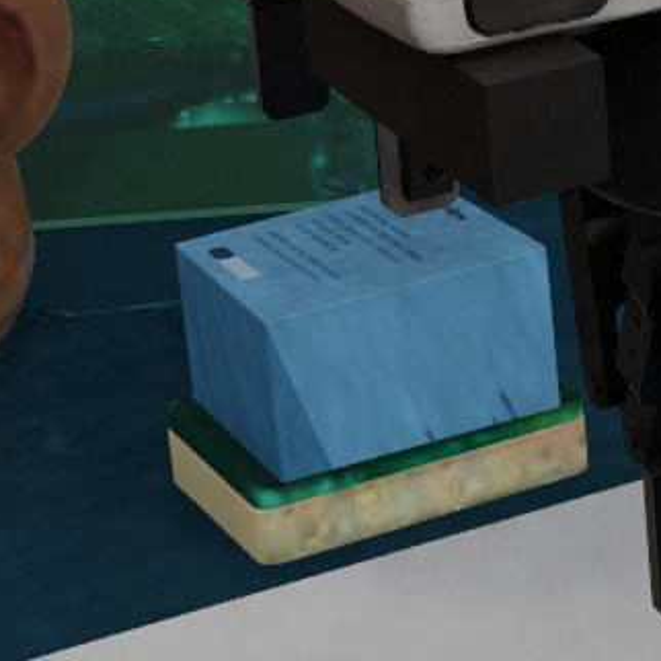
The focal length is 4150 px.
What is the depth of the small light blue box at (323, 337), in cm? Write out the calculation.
Physical size ≈ 11.6 cm
Edges: (190, 373), (547, 278)
Apparent size = sqrt((547 - 190)^2 + (373 - 278)^2) = 369 px
Depth = focal length * physical size / apparent size = 4150 * 11.6 / 369 = 130.5 cm
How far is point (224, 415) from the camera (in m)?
1.261
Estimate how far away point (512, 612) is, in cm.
117.8
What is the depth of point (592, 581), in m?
1.191
